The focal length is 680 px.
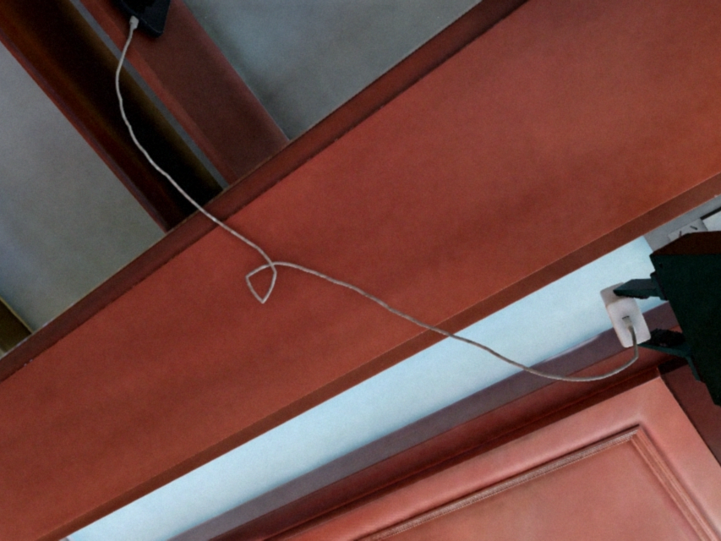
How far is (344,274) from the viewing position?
784 mm

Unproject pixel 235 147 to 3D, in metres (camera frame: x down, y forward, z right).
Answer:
(-0.168, 0.921, -0.171)

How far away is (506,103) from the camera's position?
26.47 inches

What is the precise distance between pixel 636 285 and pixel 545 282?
10.8cm

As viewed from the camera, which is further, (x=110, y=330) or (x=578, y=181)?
(x=110, y=330)

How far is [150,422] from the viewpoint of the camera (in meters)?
0.94

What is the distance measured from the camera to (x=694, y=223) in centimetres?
75.2

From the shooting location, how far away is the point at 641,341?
26.76 inches

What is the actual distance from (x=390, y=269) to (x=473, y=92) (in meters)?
0.21

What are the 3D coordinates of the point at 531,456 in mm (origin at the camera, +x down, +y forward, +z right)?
(226, 837, 208)

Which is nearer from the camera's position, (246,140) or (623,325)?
(623,325)

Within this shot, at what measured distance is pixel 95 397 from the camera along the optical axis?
3.069 feet

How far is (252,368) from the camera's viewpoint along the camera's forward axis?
0.87m

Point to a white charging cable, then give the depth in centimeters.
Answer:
(405,316), 70.9 centimeters

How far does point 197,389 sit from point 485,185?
0.46 meters

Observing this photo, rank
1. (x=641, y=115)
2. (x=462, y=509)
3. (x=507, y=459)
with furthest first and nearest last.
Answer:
1. (x=462, y=509)
2. (x=507, y=459)
3. (x=641, y=115)

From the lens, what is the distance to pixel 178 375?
0.89 metres

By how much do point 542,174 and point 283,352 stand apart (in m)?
0.38
